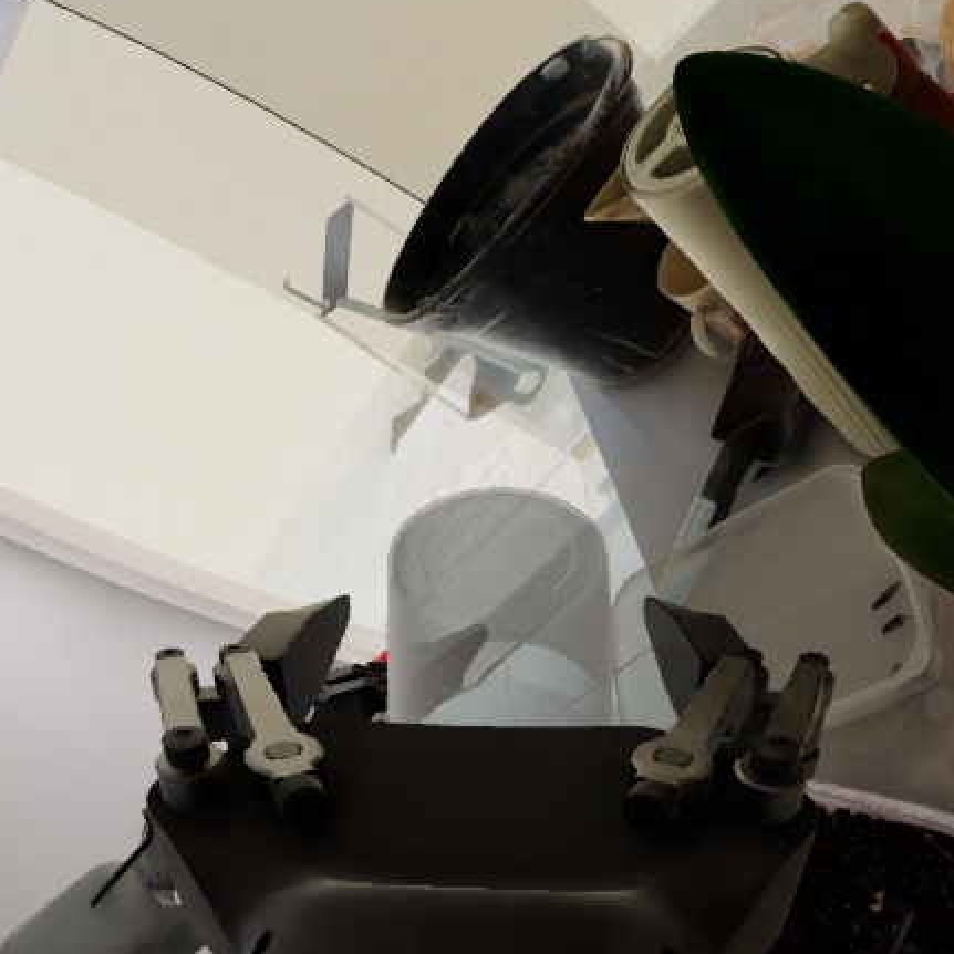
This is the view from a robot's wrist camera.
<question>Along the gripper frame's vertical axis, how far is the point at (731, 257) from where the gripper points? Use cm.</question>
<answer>12.1cm up</answer>
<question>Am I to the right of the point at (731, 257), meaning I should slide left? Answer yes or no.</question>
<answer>no</answer>
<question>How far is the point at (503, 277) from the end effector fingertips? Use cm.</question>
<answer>approx. 34.1cm</answer>
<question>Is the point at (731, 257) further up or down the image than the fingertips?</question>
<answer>up</answer>
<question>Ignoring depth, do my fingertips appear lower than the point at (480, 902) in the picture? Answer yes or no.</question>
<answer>no</answer>
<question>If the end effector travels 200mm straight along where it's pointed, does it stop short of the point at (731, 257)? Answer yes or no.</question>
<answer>no</answer>
